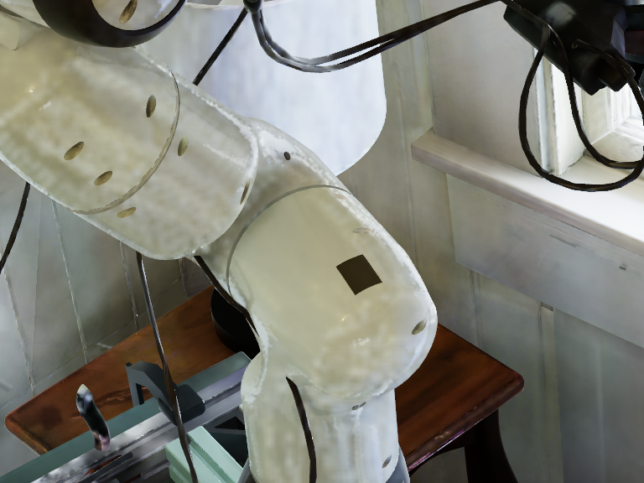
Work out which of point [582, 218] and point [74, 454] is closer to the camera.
Point [74, 454].
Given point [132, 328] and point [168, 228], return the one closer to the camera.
Point [168, 228].
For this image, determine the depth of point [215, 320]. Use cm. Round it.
About 260 cm.
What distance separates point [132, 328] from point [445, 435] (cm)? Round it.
About 46 cm.
